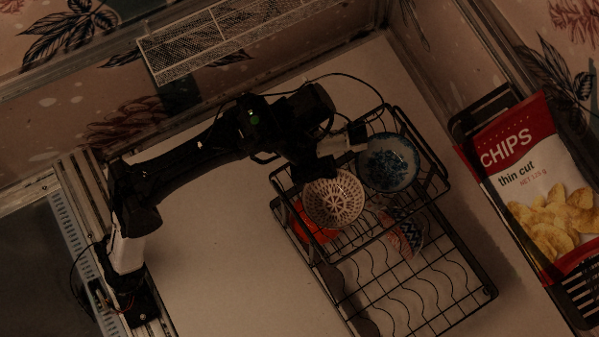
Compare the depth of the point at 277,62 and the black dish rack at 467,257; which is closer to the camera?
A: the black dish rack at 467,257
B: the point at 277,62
A
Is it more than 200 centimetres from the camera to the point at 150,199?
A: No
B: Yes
A
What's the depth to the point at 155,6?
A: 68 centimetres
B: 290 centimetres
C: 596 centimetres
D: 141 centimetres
D
